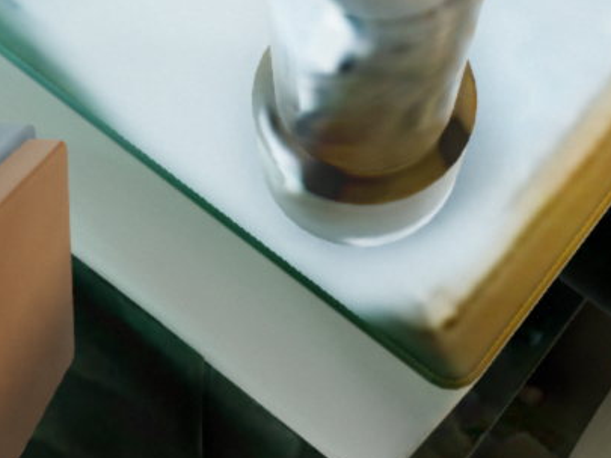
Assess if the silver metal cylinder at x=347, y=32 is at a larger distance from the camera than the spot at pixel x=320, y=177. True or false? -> false
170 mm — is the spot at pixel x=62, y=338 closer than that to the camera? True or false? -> true
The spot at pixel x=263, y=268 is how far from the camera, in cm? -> ~16.8 cm
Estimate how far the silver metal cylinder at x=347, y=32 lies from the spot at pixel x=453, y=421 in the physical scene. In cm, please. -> ~29.4 cm
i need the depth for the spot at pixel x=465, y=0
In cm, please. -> ~10.3 cm
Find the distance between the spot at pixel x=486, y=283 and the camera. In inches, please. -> ~6.2 in
